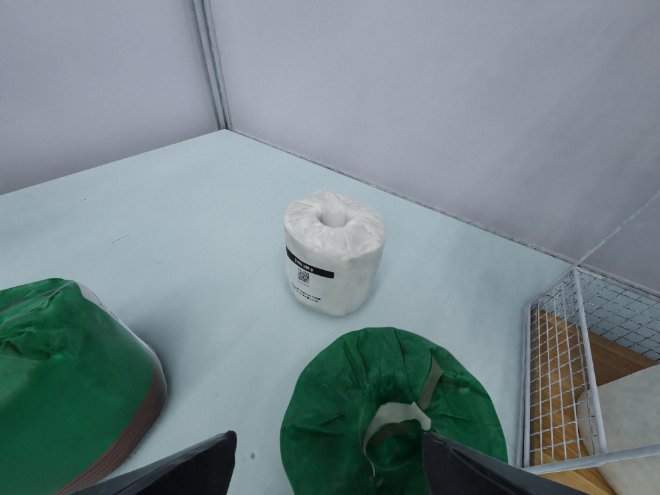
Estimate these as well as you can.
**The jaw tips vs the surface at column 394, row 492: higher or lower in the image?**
Higher.

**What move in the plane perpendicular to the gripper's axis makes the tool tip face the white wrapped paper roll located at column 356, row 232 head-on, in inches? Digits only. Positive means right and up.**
[+1.0, +1.4]

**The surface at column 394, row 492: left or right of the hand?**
right

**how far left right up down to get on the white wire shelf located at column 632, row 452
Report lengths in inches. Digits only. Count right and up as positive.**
[+6.6, -2.3]

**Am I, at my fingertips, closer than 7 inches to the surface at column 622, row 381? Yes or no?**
No.

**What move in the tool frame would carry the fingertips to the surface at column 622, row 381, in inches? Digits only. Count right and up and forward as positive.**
[+10.0, -3.2, +4.2]

